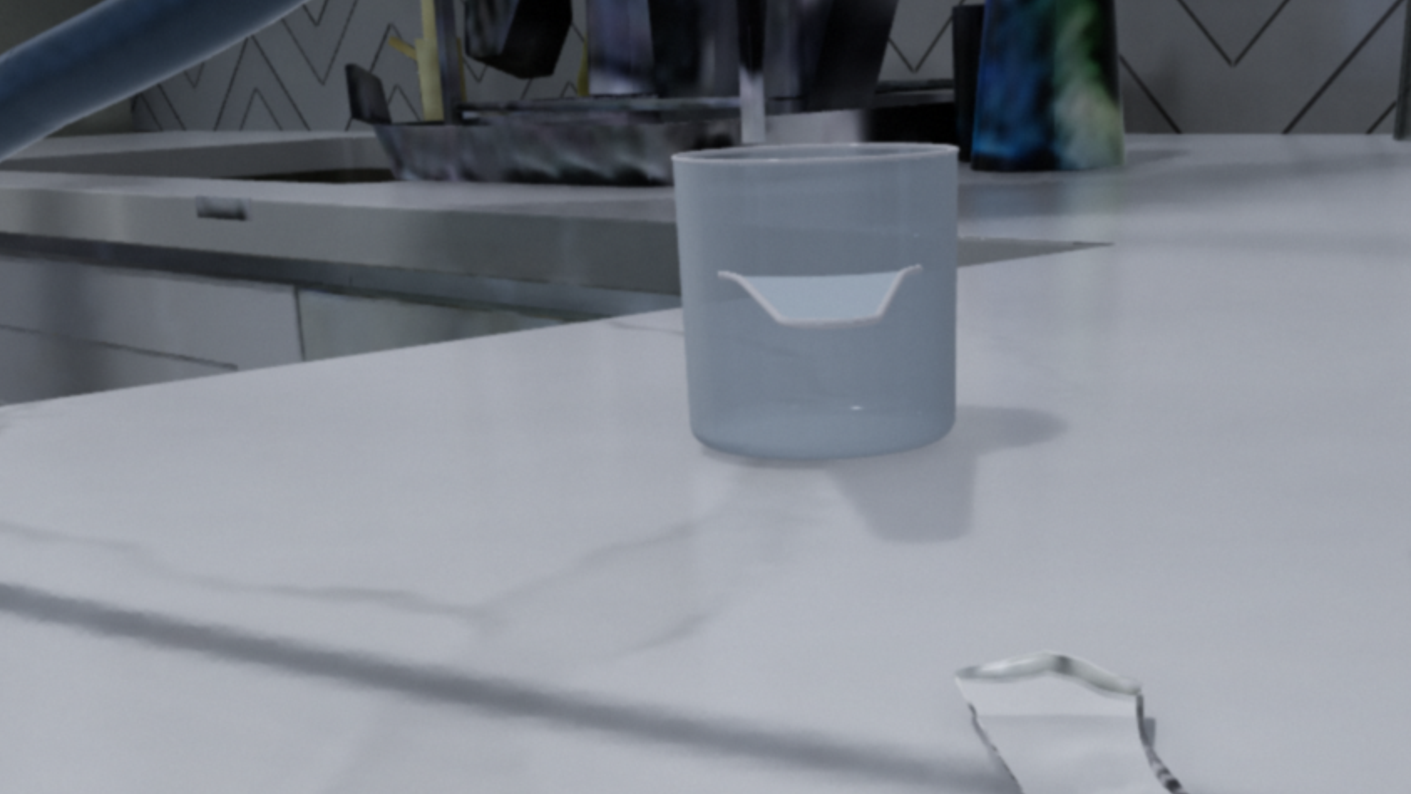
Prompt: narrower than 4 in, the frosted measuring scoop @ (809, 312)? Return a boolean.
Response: true

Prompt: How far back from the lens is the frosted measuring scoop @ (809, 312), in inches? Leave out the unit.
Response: 10.6

